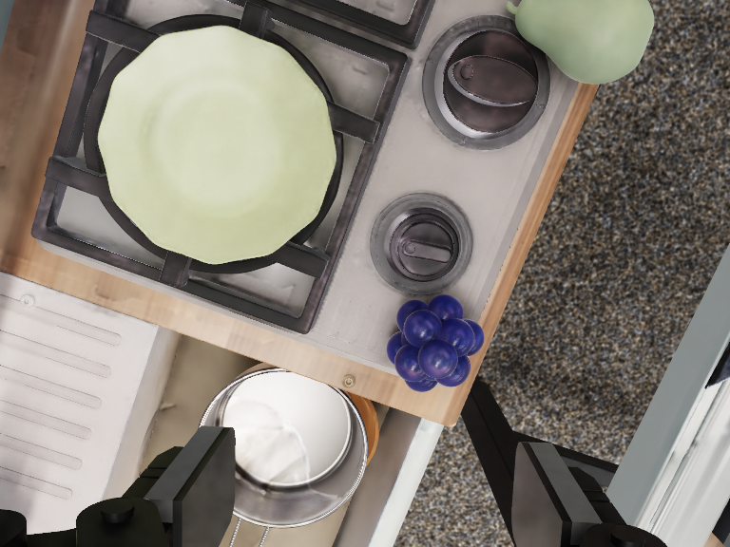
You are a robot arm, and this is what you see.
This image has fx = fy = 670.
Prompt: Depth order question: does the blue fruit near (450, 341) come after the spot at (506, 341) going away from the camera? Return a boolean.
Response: False

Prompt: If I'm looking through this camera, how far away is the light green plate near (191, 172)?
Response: ~289 mm.

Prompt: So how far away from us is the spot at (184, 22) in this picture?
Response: ~286 mm.

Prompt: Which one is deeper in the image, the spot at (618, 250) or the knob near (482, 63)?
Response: The spot at (618, 250).

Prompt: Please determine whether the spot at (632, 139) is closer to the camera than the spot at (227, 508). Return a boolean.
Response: False

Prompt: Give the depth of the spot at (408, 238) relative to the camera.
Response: ~303 mm.

